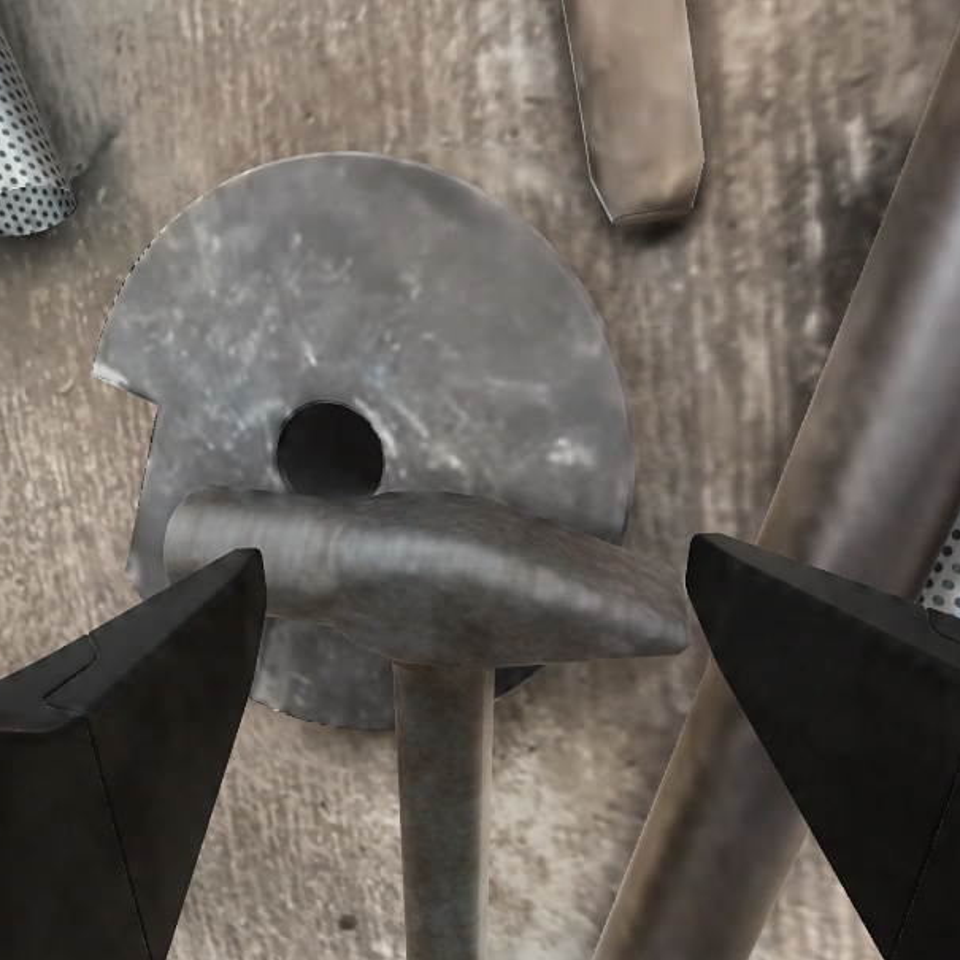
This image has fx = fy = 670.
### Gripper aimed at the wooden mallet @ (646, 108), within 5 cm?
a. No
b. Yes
a

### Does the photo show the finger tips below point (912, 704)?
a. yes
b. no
b

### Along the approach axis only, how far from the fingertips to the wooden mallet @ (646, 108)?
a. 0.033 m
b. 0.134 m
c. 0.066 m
b

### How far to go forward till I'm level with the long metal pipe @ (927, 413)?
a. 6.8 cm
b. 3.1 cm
a

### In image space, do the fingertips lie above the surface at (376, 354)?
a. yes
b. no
b

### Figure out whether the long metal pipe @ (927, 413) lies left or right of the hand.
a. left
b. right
b

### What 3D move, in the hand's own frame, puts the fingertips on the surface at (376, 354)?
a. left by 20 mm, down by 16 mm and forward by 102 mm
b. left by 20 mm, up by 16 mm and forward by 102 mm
b

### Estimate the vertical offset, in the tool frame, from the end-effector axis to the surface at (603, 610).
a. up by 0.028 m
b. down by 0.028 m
b

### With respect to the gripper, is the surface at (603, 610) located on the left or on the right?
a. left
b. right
b

